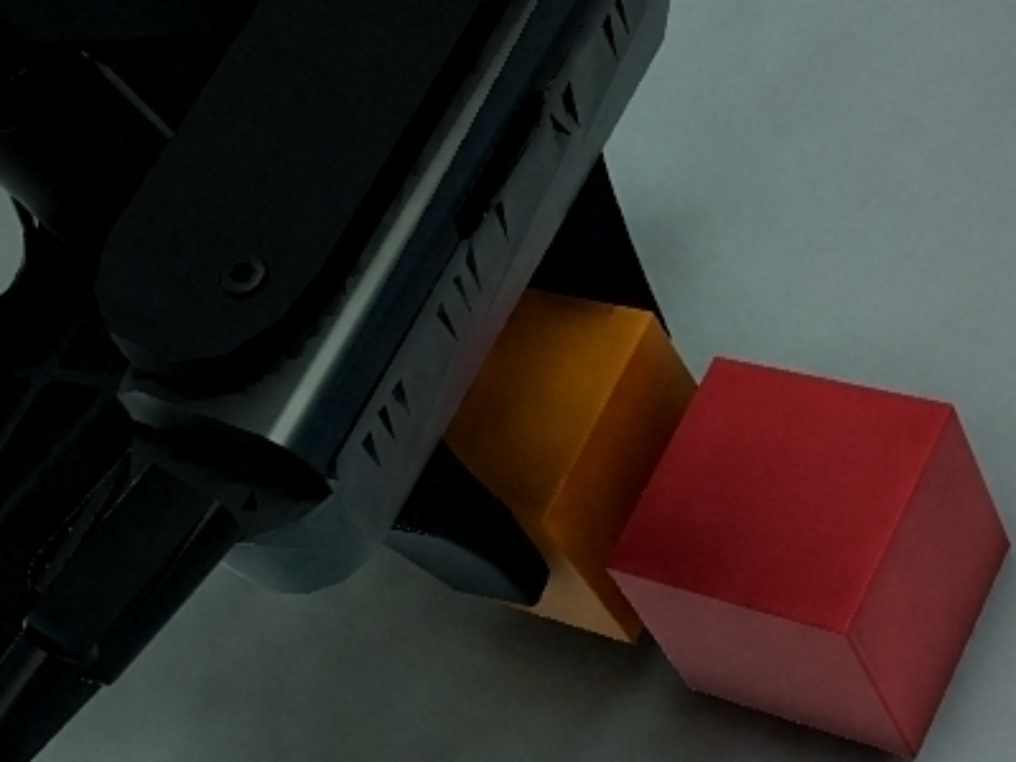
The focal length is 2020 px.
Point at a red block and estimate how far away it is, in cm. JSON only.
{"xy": [841, 577], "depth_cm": 28.4}
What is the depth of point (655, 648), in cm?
33.9
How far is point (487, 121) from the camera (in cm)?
19.3
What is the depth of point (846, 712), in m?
0.304
